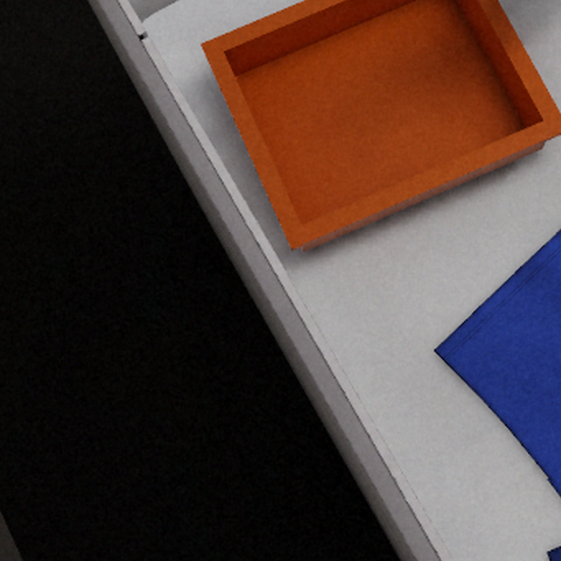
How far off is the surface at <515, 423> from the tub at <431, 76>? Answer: 45 cm
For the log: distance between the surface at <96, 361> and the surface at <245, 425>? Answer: 32 cm
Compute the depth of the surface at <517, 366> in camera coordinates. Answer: 116 cm
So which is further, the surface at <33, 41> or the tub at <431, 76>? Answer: the surface at <33, 41>
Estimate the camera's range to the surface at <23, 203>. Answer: 206 cm
